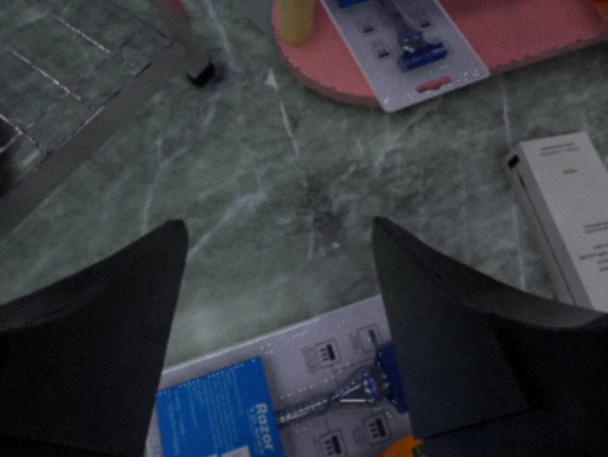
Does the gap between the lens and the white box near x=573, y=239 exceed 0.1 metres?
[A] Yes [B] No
[A] Yes
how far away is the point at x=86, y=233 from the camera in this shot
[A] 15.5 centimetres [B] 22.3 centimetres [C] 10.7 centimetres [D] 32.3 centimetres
[D] 32.3 centimetres
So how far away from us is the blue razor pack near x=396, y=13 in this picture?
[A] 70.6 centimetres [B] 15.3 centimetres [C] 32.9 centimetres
[C] 32.9 centimetres
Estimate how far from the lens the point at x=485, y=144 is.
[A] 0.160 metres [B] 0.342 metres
[B] 0.342 metres
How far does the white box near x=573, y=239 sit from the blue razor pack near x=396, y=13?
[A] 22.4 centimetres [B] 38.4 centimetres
[A] 22.4 centimetres
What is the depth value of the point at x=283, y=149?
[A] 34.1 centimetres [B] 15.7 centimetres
[A] 34.1 centimetres
